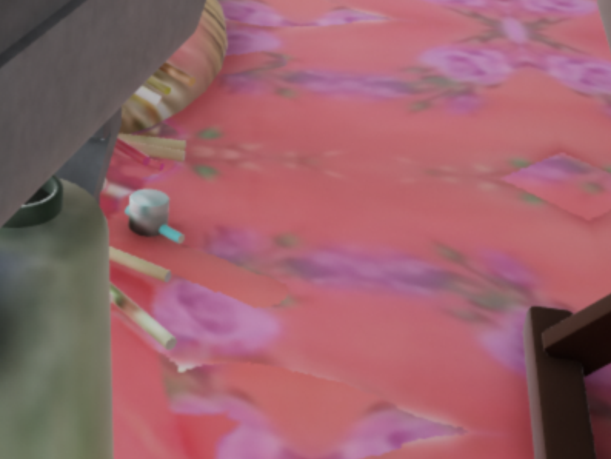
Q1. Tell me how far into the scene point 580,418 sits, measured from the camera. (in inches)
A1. around 30.4 in

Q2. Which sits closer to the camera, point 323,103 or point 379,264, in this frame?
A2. point 379,264

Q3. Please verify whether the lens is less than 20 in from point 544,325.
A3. no

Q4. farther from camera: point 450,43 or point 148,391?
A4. point 450,43

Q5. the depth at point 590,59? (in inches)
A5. around 52.2 in

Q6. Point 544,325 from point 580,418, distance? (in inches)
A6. around 3.7 in

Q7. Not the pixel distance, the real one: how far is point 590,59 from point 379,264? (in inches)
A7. around 18.7 in

